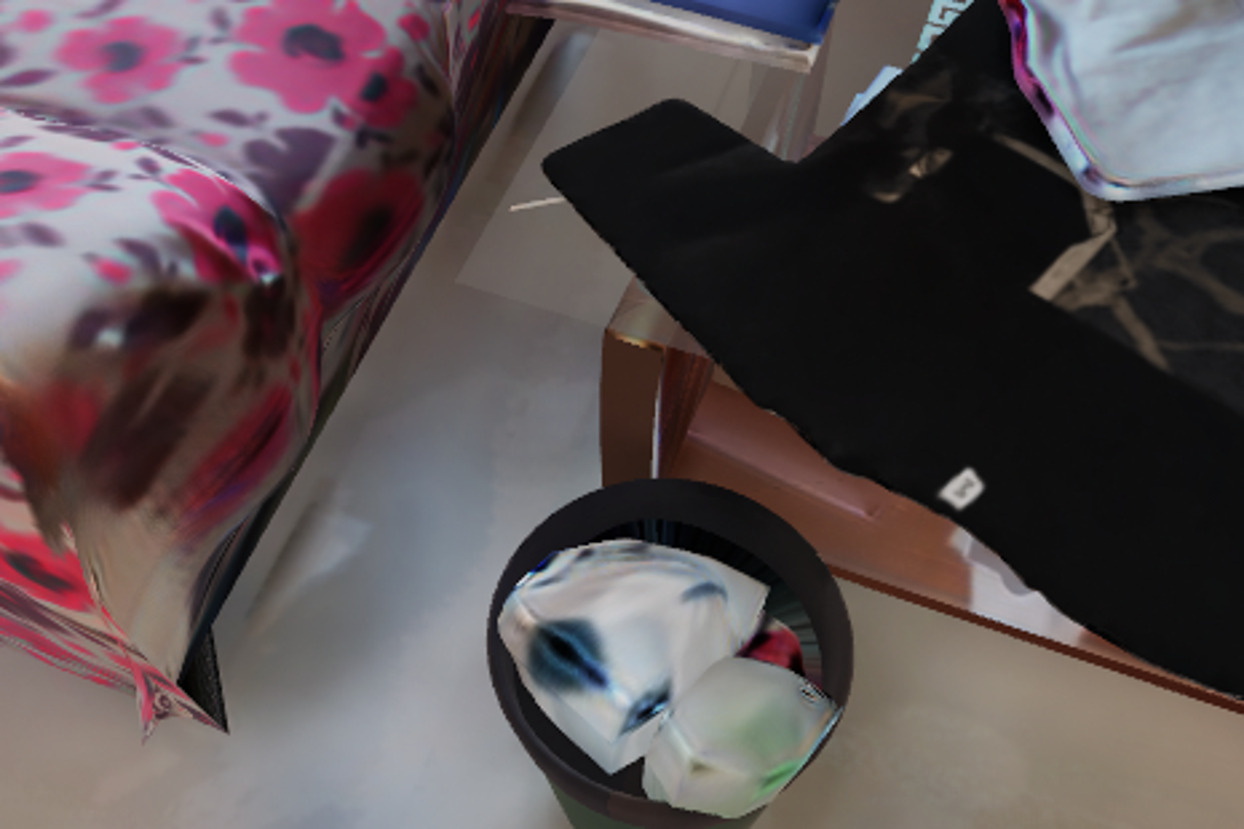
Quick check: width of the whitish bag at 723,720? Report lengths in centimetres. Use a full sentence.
Side to side, the width of the whitish bag at 723,720 is about 9.2 cm.
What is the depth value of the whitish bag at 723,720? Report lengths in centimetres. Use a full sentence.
From the viewpoint of this photo, the whitish bag at 723,720 is 90.0 cm away.
